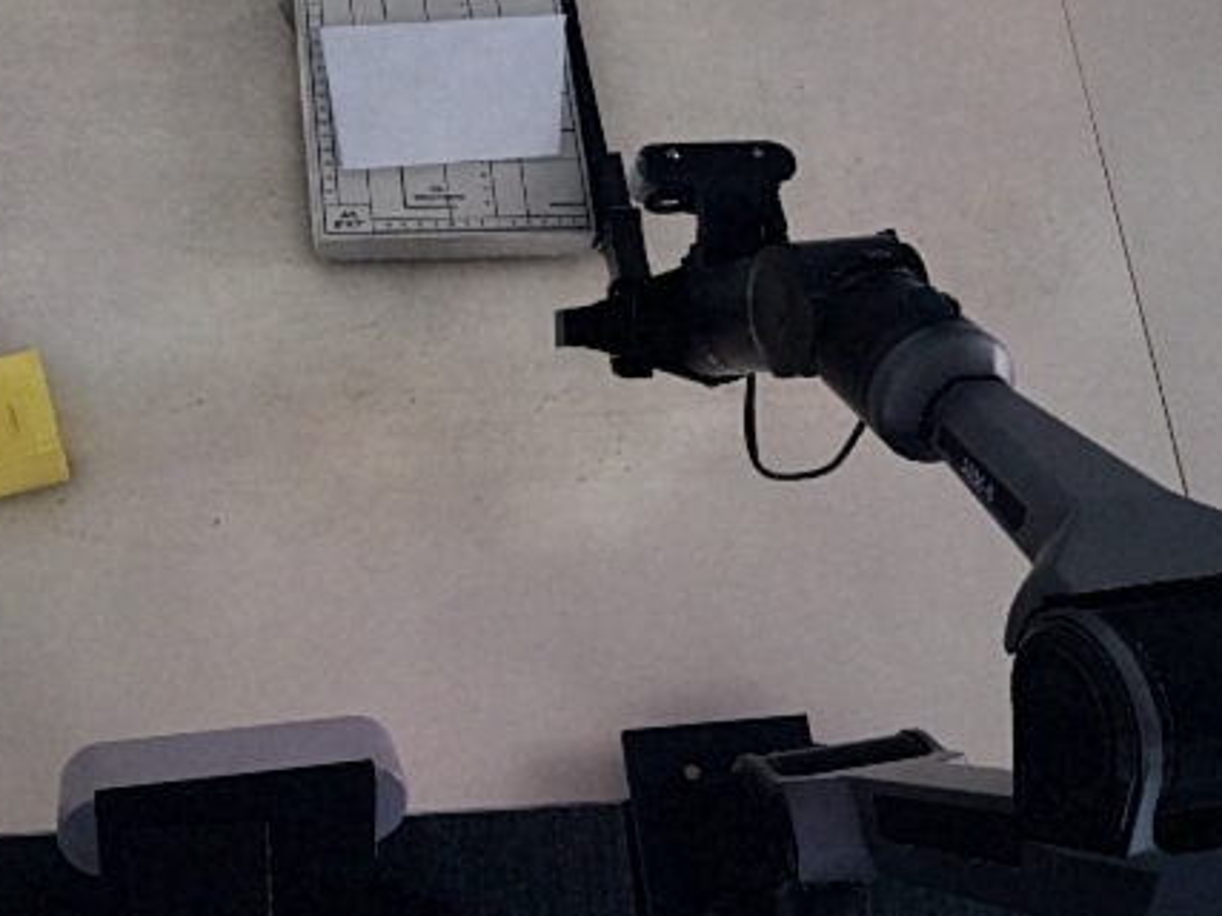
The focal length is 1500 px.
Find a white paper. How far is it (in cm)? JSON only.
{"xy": [450, 90], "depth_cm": 97.6}
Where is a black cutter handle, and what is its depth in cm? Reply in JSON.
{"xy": [625, 250], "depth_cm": 92.0}
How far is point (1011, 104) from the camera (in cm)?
108.2
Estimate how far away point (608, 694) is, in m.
0.884
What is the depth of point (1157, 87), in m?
1.110
